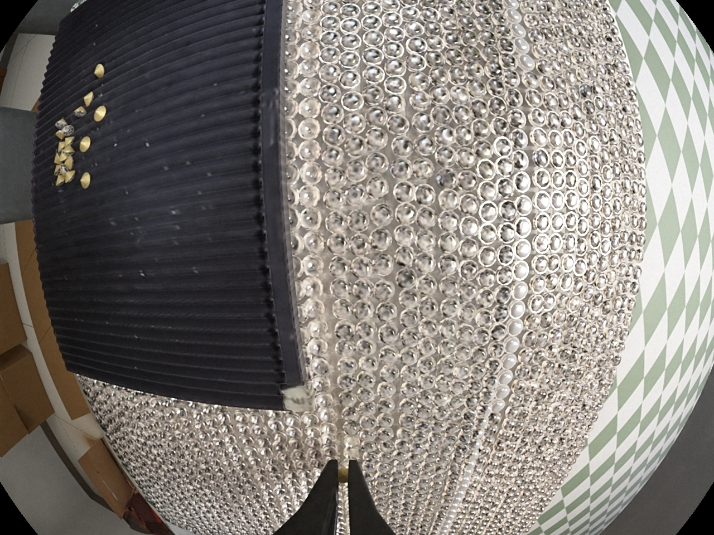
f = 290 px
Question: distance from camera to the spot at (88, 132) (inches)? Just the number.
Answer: 3

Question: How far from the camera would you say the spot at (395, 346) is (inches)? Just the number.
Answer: 4

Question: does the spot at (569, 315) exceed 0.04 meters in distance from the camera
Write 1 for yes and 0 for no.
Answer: 1

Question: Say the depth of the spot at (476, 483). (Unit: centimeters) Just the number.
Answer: 11

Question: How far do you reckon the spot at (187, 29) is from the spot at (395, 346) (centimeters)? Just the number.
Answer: 13

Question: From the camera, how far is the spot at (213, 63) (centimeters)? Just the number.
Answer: 7

